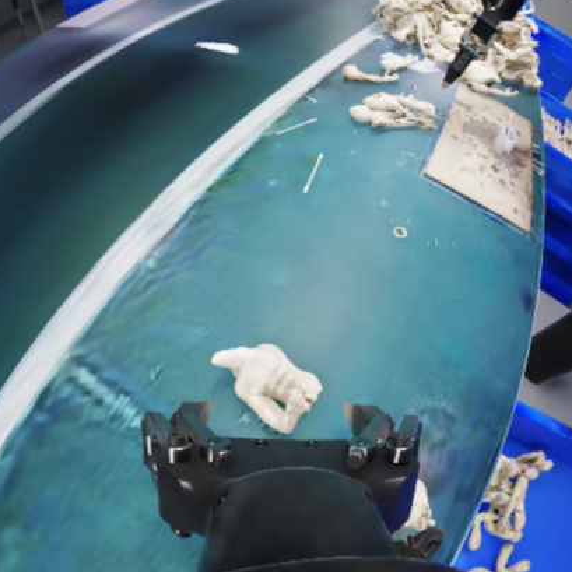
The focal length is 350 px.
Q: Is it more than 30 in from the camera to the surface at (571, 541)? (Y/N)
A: N
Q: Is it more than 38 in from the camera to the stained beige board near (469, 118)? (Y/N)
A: N
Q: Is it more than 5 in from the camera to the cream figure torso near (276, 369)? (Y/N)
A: Y
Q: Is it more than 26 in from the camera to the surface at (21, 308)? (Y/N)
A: N
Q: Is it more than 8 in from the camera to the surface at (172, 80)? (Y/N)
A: Y
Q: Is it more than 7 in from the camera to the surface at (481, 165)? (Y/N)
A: Y
